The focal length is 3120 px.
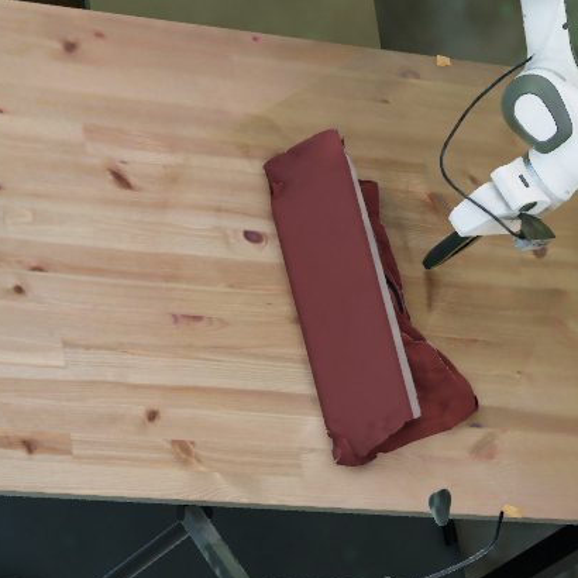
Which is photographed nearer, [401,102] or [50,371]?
[50,371]

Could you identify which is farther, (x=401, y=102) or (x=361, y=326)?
(x=401, y=102)

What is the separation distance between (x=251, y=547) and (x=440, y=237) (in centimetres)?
77.5

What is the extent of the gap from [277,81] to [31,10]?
1.279ft

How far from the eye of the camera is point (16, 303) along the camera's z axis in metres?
4.20

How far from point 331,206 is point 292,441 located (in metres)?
0.34

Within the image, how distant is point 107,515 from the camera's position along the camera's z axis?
500.2 centimetres

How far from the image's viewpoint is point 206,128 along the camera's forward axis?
175.66 inches

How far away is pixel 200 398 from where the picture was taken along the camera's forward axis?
4.28 metres

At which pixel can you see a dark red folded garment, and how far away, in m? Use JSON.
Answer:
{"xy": [354, 309], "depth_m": 4.359}

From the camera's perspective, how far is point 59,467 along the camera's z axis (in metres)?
4.13

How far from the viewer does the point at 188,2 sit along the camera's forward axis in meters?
4.75

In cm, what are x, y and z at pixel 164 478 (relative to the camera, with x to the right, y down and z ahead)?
(-16.8, 25.5, 419.7)

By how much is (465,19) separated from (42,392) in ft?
4.67

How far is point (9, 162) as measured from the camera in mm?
4280

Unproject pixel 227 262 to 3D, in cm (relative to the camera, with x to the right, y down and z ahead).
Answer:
(-8.6, -3.7, 438.6)

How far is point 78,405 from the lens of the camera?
417.8 cm
